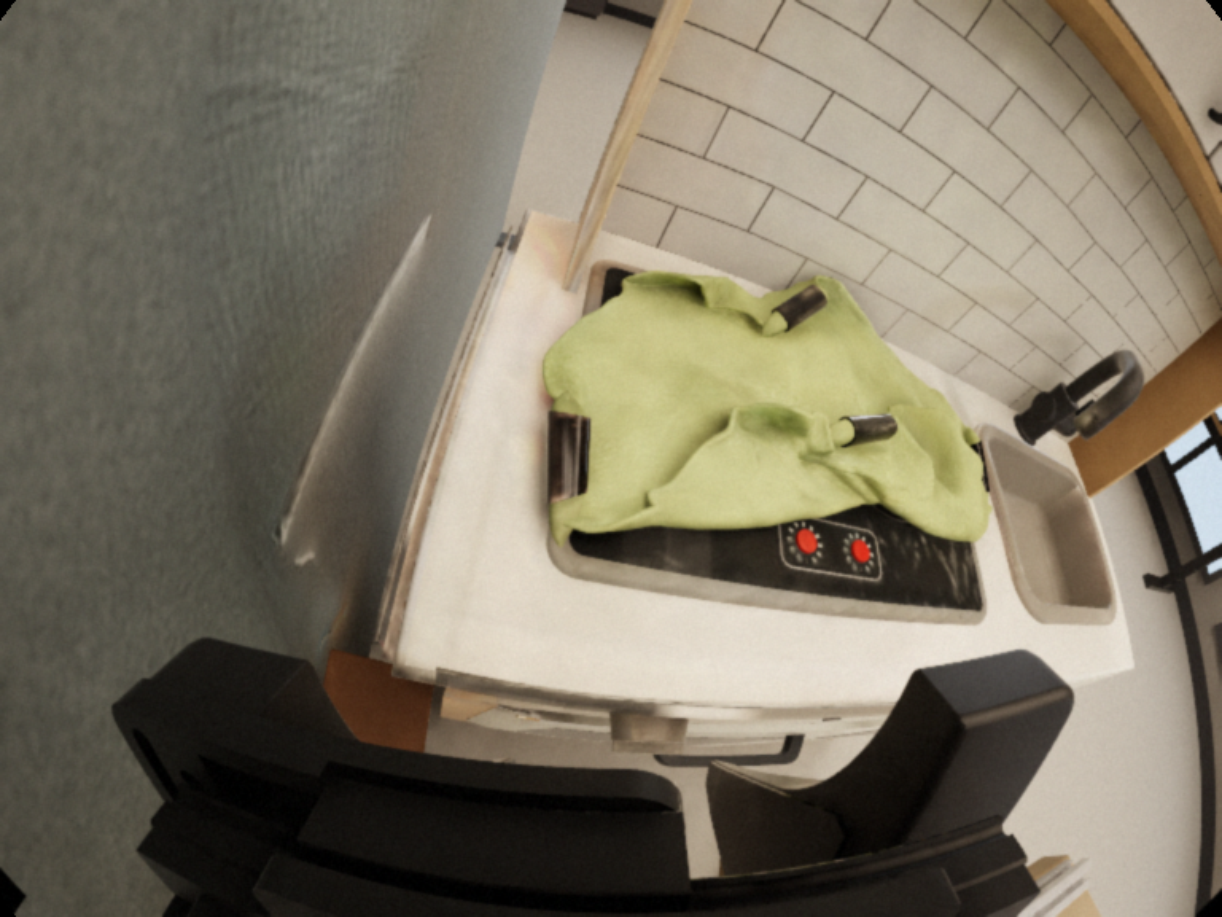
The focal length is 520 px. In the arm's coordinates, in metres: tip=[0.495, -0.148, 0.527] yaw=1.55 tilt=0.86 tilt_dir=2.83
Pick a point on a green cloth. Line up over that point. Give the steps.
Green cloth: pixel (635, 451)
Where the gripper would land: (477, 743)
Gap right in the image ≈ 0.015 m
Gap up in the image ≈ 0.131 m
Image right, in the arm's axes = (cos(yaw), sin(yaw)) = (cos(1.55), sin(1.55)) = (0.021, 1.000)
Image up, in the arm's axes = (-sin(yaw), cos(yaw)) = (-1.000, 0.021)
Move = gap right × image right + gap up × image up = 0.015 × (0.021, 1.000) + 0.131 × (-1.000, 0.021) = (-0.131, 0.018) m
New position = tip + move = (0.495, -0.148) + (-0.131, 0.018) = (0.364, -0.130) m
Distance to move = √((-0.131)² + 0.018²) = 0.132 m
Already lined up (within 0.02 m)? 0.132 ≥ 0.02, so no
